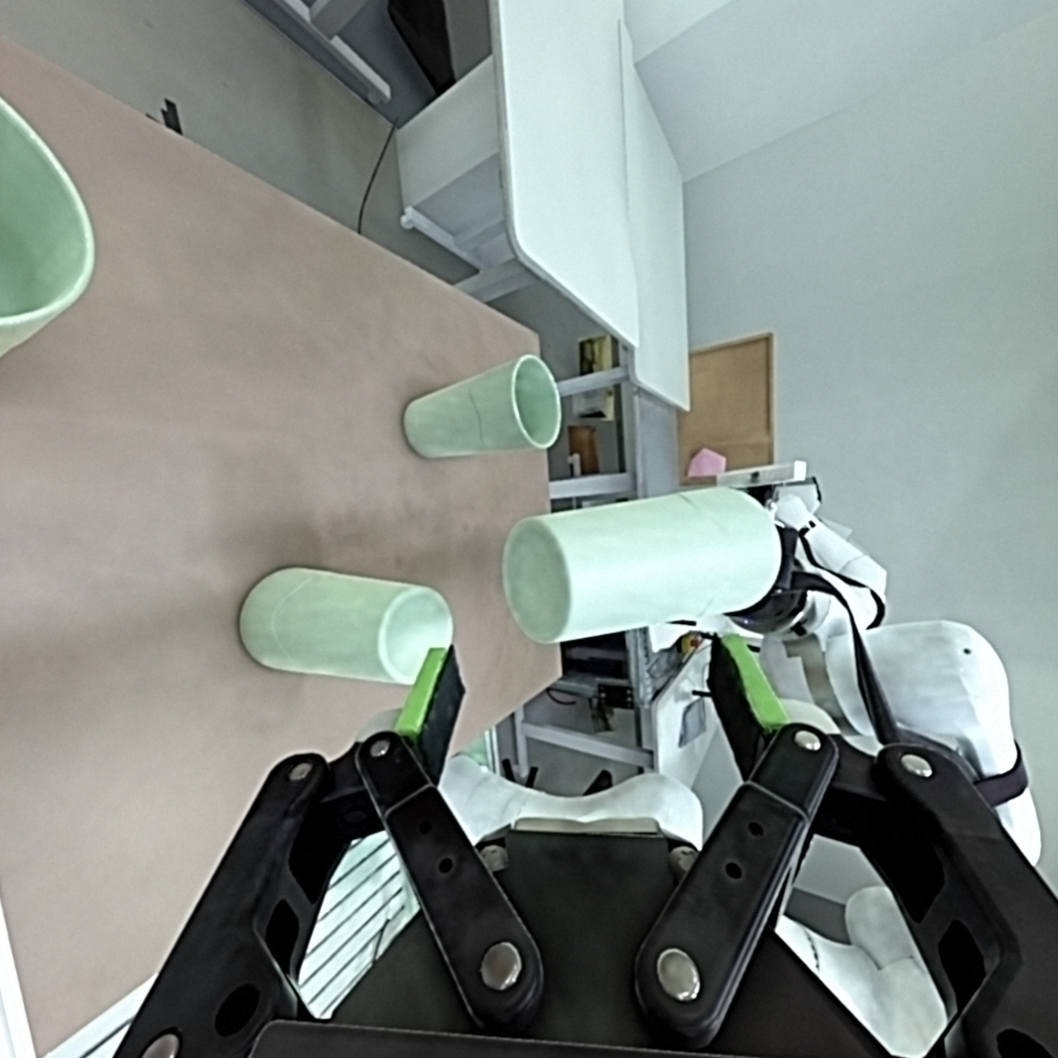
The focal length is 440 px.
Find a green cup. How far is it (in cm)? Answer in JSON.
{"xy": [736, 543], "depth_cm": 25.7}
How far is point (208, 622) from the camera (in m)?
0.34
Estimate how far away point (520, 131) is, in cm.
70.7
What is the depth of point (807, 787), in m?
0.09
